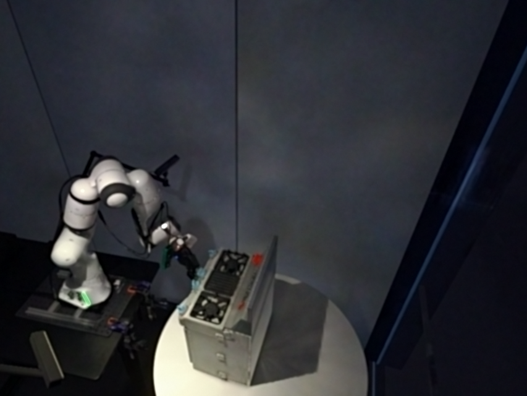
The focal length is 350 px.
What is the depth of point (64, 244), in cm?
131.4
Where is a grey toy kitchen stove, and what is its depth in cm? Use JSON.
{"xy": [231, 315], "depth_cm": 126.0}
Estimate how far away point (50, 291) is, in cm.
165.9
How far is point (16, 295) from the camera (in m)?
1.652
